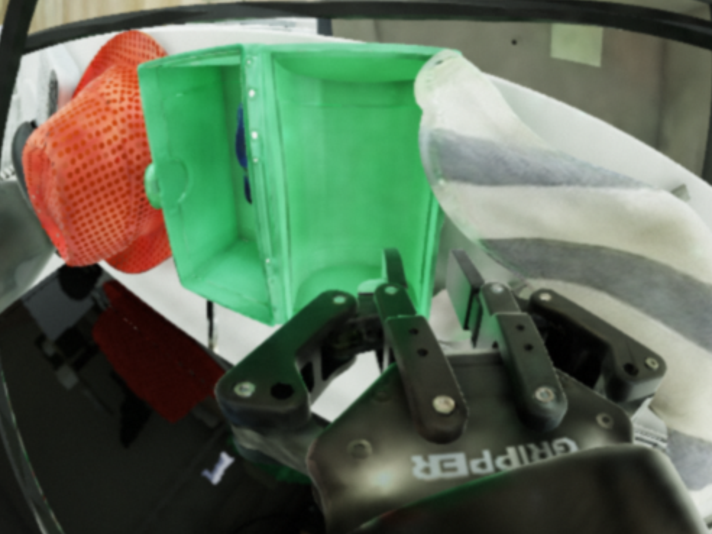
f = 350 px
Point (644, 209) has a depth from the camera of 8.1 cm.
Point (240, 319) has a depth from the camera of 31.3 cm.
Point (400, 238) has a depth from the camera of 18.9 cm.
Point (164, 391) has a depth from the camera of 25.7 cm.
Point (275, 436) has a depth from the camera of 7.6 cm.
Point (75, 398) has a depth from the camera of 22.7 cm.
